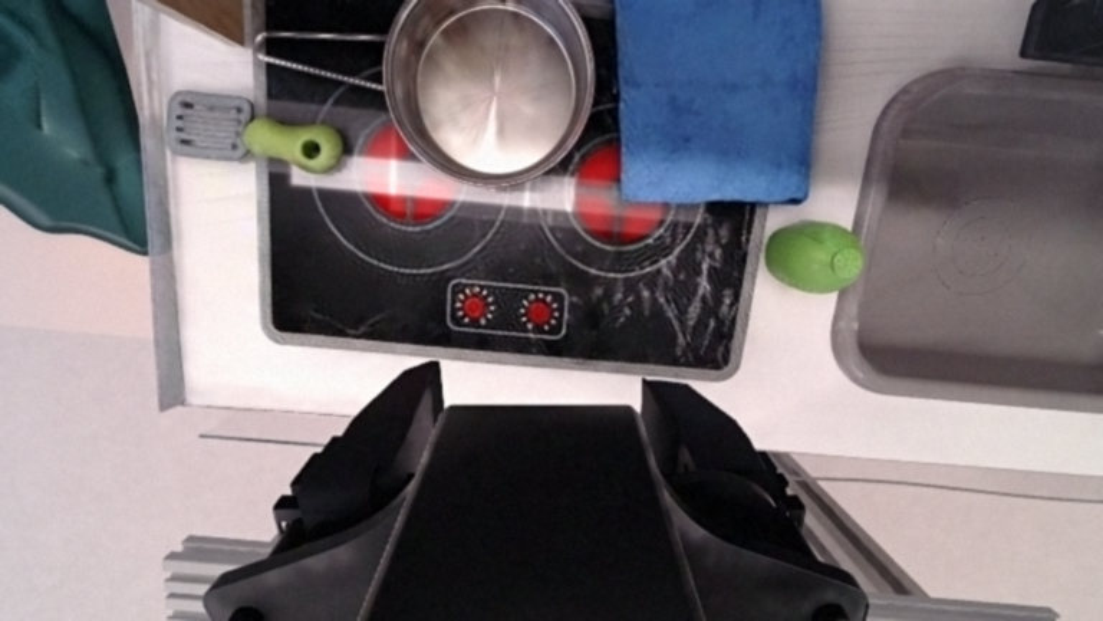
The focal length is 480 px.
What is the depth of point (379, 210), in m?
0.261
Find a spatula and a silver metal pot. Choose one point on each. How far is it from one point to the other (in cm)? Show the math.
Spatula: pixel (285, 143), depth ≈ 24.2 cm
Silver metal pot: pixel (460, 102), depth ≈ 25.0 cm
Difference in the image plane ≈ 8.9 cm
Depth difference = 25.0 - 24.2 = 0.8 cm
Total distance = √(difference in the image plane² + depth difference²) = √(8.9² + 0.8²) = 8.9 cm
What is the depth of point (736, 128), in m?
0.249
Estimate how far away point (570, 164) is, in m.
0.257
